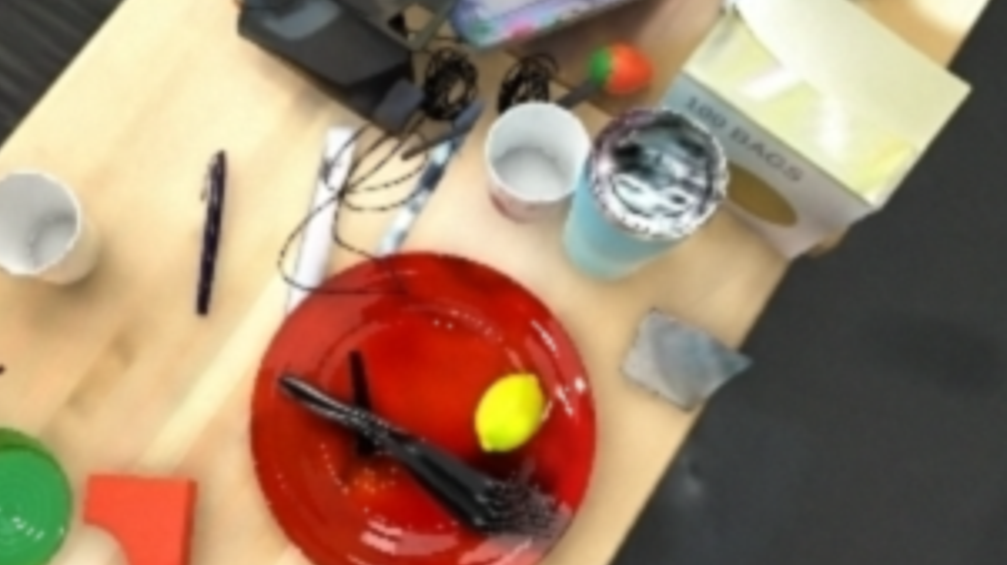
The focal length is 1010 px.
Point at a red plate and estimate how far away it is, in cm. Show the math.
Pixel: (322, 483)
Edges: (250, 427), (595, 427)
Size in pixels = 595 - 250 = 345 px
Actual size ≈ 26.0 cm
Distance from the camera = focal length · actual size / size in pixels = 1010 · 26.0 / 345 = 76.1 cm
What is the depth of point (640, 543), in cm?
169.3
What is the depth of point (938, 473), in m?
1.704
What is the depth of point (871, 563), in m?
1.670
